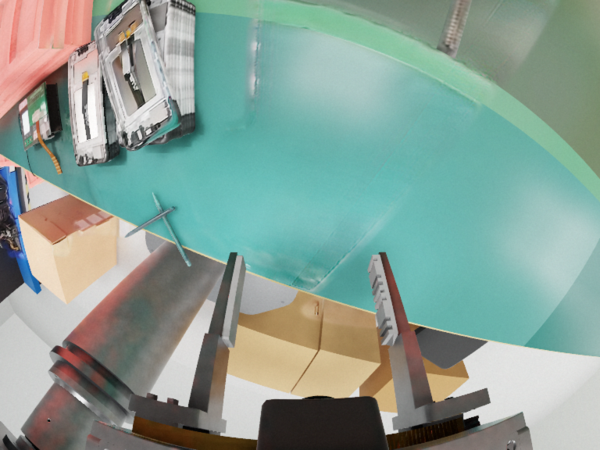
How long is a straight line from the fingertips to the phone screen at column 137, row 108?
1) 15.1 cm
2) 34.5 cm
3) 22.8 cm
3

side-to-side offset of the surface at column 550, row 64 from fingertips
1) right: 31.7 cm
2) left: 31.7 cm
1

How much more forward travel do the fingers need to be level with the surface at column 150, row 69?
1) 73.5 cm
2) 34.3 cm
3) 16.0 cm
3

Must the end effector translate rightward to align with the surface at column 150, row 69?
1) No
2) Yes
1

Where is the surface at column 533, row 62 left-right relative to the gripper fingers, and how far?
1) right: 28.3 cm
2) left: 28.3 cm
1

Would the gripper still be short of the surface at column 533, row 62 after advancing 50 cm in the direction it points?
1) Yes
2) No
2

